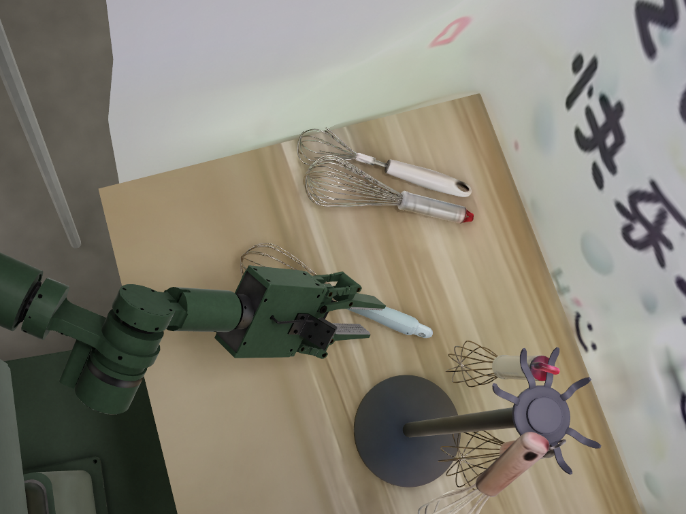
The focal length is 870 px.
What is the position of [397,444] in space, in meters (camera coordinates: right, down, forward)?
(0.069, 0.238, 1.096)

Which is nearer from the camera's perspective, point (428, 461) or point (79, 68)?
point (428, 461)

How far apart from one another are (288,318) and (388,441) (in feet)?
0.83

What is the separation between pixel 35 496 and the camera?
824 mm

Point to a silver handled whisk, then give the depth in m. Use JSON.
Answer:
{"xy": [422, 202], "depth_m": 1.161}

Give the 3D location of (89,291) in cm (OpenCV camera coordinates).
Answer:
(-52.5, 7.1, 179.0)

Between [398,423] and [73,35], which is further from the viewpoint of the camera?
[73,35]

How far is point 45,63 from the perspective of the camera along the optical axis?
1884 millimetres

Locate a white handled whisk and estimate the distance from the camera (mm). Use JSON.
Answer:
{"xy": [395, 166], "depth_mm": 1166}

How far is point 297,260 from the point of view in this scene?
1106mm

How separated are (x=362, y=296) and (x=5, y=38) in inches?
19.62

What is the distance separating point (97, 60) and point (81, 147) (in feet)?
0.68

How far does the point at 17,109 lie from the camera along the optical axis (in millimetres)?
1104

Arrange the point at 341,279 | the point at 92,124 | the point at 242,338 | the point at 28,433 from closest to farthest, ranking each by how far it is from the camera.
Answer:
the point at 242,338 → the point at 341,279 → the point at 28,433 → the point at 92,124

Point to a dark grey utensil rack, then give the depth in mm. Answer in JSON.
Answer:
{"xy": [405, 416], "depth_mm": 1106}

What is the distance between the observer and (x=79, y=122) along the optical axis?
6.130 ft

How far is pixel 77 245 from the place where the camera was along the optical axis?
1.79m

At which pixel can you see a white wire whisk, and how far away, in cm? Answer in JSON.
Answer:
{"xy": [523, 449], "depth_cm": 72.3}

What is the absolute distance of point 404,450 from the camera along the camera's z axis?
3.596ft

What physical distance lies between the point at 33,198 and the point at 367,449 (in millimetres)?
1056

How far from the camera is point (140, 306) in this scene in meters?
0.80
